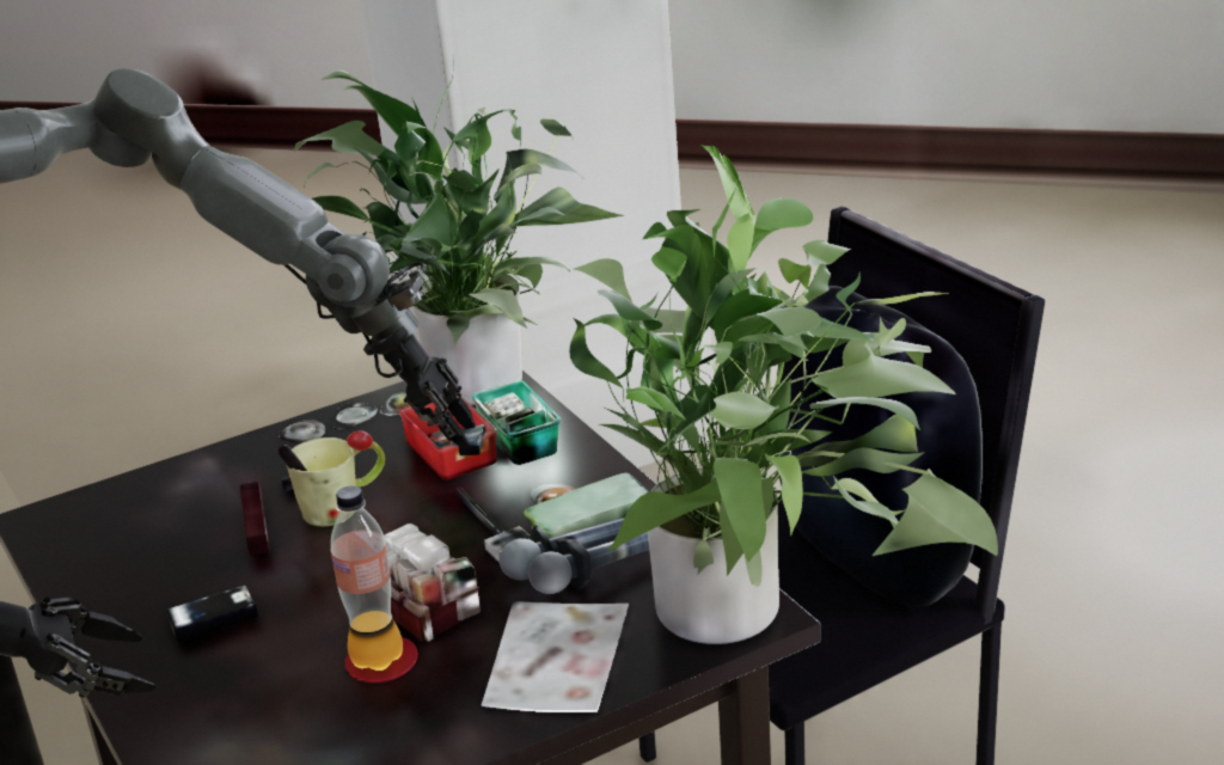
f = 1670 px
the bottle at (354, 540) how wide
I'd put it at 0.06 m.
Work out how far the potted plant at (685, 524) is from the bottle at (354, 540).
Roughly 0.39 m in a straight line.
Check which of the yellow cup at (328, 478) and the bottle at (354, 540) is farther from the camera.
The yellow cup, it's more distant.
